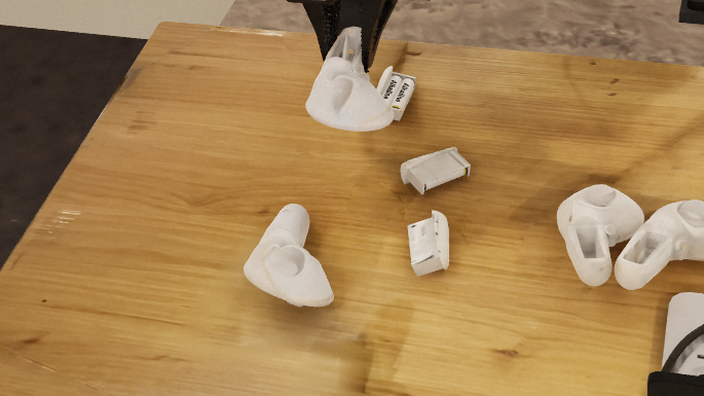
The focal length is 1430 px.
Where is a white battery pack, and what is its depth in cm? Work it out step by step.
Pixel: (421, 179)
Edge pixels: (403, 181), (464, 158)
Size in pixels = sqrt((464 - 403)^2 + (181 - 158)^2) = 65 px
Physical size ≈ 5.6 cm
Distance from the camera = focal length * physical size / size in pixels = 1430 * 5.6 / 65 = 123.2 cm
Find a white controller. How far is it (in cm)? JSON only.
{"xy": [349, 109], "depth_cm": 116.2}
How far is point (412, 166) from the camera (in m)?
1.225
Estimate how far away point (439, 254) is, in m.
1.130
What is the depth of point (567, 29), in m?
1.769
